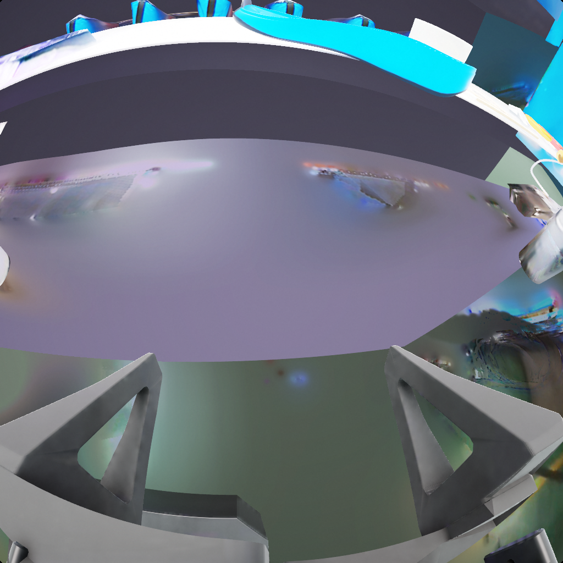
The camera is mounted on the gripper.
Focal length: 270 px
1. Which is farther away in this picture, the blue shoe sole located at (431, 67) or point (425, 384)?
Probably the blue shoe sole located at (431, 67).
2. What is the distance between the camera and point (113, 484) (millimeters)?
Close to 68 mm.
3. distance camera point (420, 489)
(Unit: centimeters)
Roughly 7 cm from the viewpoint.
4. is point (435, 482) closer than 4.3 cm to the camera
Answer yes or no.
no
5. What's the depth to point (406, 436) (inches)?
3 in, roughly.
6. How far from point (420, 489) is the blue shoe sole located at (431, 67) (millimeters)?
That's roughly 260 mm.
